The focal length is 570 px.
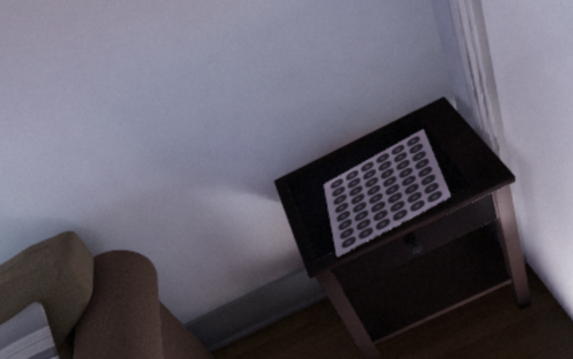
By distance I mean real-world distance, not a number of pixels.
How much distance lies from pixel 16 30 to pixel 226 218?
0.81 metres

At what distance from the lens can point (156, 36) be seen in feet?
4.72

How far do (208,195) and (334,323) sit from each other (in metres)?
0.69

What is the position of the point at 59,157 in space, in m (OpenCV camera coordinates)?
(-0.619, -0.057, 1.570)

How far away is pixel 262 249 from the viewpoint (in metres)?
1.96

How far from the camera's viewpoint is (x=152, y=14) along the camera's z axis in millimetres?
1402

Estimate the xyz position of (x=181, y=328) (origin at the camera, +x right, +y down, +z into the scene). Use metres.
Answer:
(-0.348, 0.495, 1.880)

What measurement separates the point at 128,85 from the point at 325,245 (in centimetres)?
65.9

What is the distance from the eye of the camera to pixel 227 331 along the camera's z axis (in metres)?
2.15

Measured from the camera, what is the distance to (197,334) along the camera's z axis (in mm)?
2122

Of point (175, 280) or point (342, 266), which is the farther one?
point (175, 280)

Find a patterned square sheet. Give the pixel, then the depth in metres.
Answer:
(365,210), 1.505 metres

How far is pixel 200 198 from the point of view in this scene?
5.798 ft

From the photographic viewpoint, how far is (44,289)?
1.46m

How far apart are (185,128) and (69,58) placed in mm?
350

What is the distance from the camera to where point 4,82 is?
1.41 m

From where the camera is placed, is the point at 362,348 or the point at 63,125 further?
the point at 362,348

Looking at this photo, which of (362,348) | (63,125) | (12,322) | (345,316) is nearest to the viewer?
(12,322)
